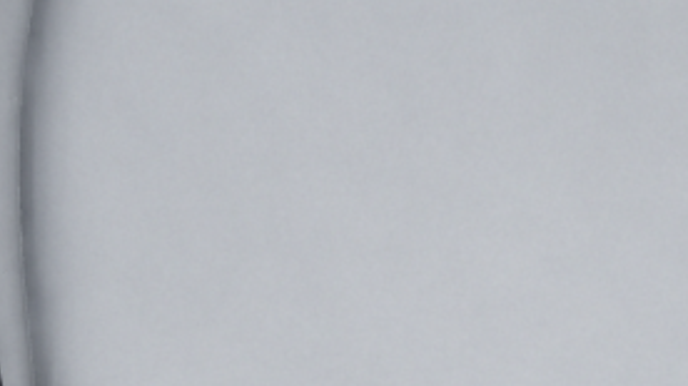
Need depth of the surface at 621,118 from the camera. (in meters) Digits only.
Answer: 0.256
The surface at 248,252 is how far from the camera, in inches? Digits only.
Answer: 10.9
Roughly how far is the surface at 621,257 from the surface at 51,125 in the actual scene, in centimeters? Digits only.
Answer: 10.5
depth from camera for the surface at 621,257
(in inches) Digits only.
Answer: 10.6
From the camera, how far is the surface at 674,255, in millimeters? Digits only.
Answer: 269
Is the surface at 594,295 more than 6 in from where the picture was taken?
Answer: yep
